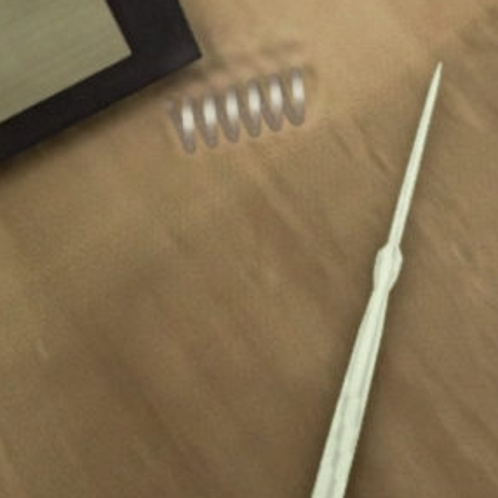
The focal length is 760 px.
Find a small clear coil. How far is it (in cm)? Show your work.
Pixel: (279, 100)
Endpoints: (175, 128), (304, 94)
Span in the image = √((304 − 175)² + (128 − 94)²) = 133 px
Actual span ≈ 3.5 cm
Depth = focal length × actual span ÷ span in the image = 760 × 3.5 ÷ 133 = 20.0 cm
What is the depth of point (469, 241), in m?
0.184
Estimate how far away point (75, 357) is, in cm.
17.7
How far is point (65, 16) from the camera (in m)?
0.179
